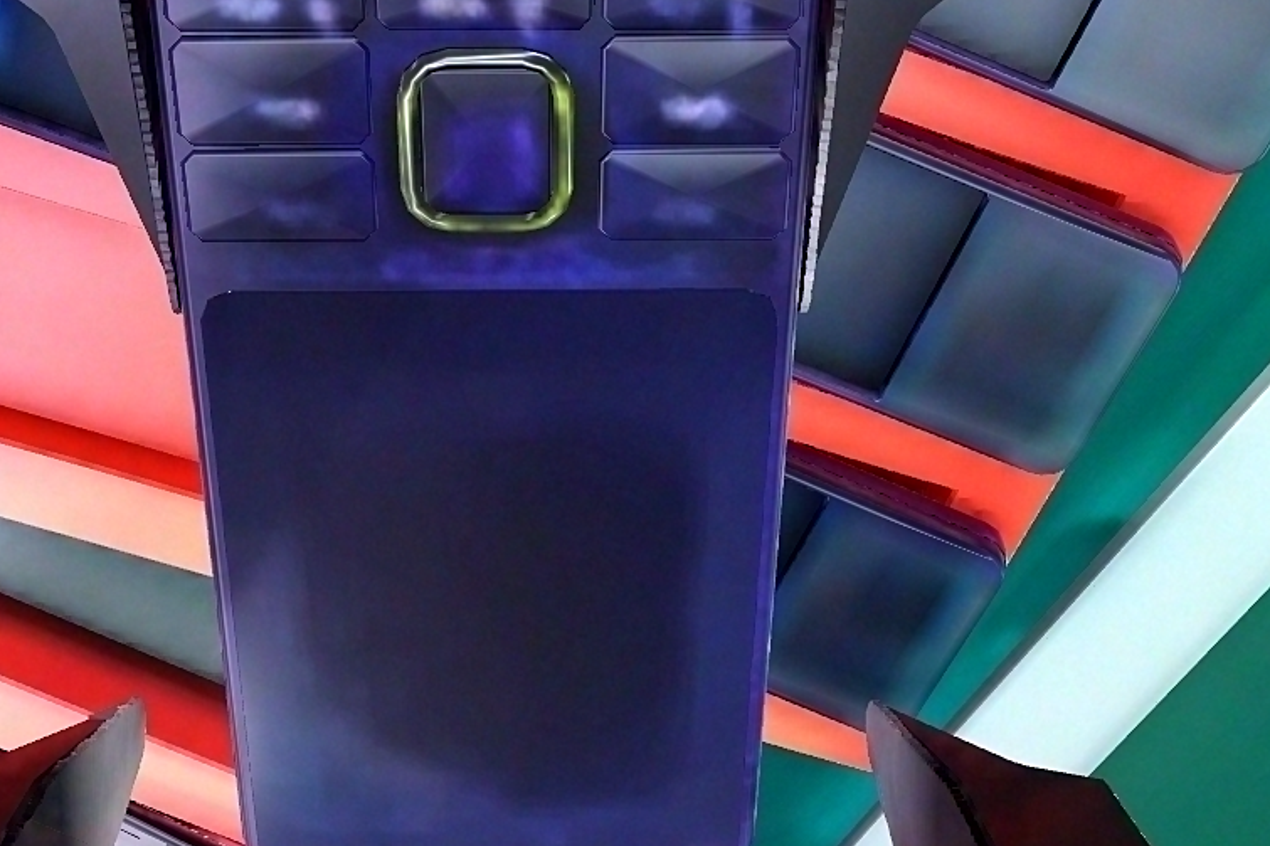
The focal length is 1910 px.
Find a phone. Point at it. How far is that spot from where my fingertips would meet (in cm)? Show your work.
Where the fingertips would meet: at (505, 719), depth ≈ 17.8 cm
Phone: at (505, 86), depth ≈ 15.3 cm
Ahead = object depth − fingertip depth = 15.3 − 17.8 = -2.5 cm
Right of the fingertips ≈ 0.0 cm
Down from the fingertips ≈ -5.6 cm
Total distance = √(ahead² + right² + down²) = √((-2.5)² + 0.0² + (-5.6)²) = 6.1 cm
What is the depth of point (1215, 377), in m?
0.406
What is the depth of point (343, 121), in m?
0.155
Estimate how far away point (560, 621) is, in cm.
18.3
